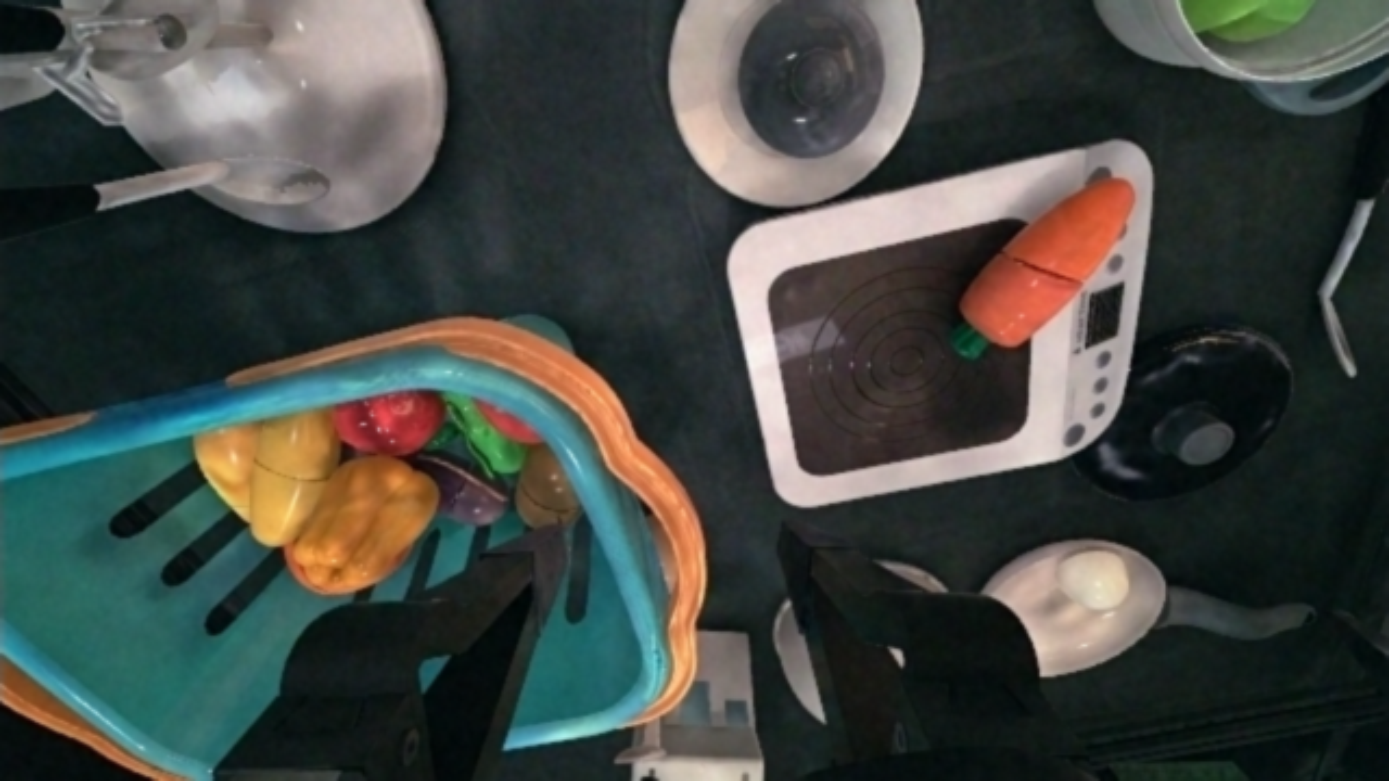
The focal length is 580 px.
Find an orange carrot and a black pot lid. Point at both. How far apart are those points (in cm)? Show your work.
Orange carrot: at (1014, 283), depth: about 22.0 cm
Black pot lid: at (1235, 395), depth: about 30.2 cm
Gap across the image: about 16.5 cm
Depth gap = 30.2 - 22.0 = 8.2 cm
Distance = sqrt(gap across the image^2 + depth gap^2) = sqrt(16.5^2 + 8.2^2) = 18.4 cm
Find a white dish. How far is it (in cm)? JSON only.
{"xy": [793, 178], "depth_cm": 25.3}
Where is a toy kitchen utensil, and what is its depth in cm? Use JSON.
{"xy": [124, 37], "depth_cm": 13.8}
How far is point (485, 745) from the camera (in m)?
0.115
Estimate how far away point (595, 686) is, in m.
0.251
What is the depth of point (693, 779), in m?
0.302
